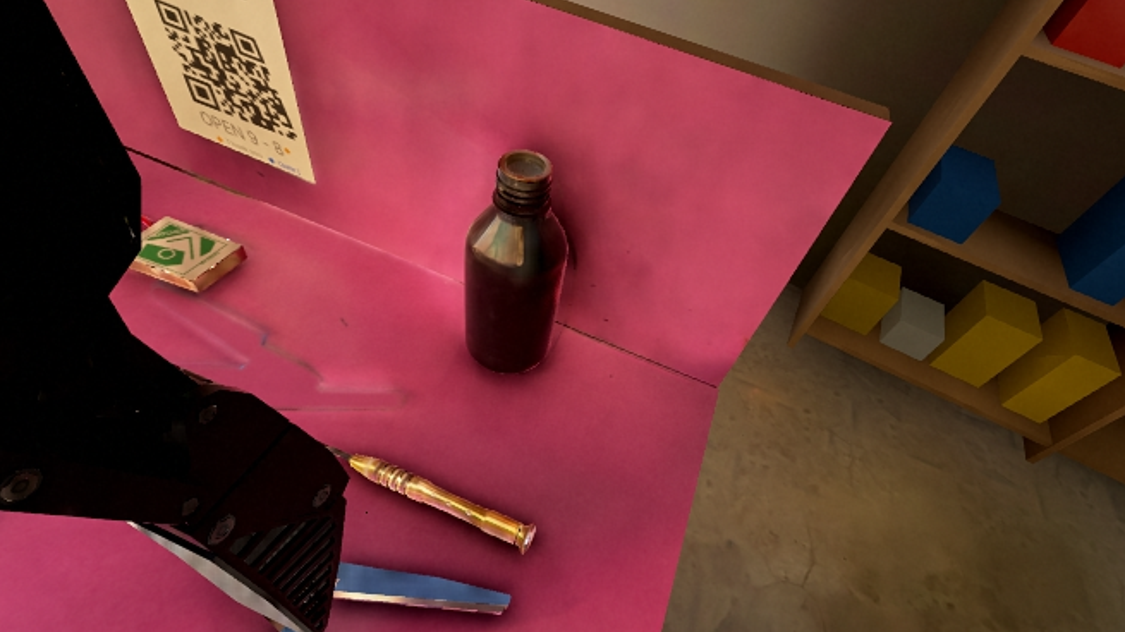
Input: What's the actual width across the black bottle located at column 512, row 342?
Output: 2 inches
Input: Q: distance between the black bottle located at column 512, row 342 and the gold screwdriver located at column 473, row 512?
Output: 3 inches
